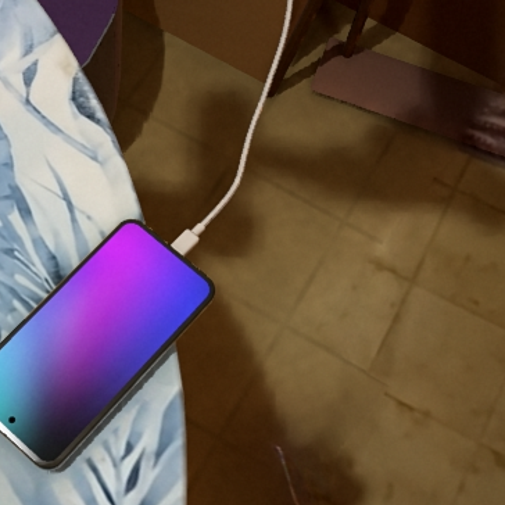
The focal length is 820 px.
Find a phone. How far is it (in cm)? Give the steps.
Pixel: (129, 287)
Edges: (2, 434), (173, 248)
Span in pixels = √((173 − 2)² + (434 − 248)²) = 253 px
Physical span ≈ 15.3 cm
Distance = focal length × physical span ÷ span in pixels = 820 × 15.3 ÷ 253 = 49.6 cm
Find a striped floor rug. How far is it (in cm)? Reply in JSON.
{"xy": [484, 122], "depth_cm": 138.3}
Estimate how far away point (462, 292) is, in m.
1.310
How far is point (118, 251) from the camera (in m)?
0.505
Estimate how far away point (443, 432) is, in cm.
123.8
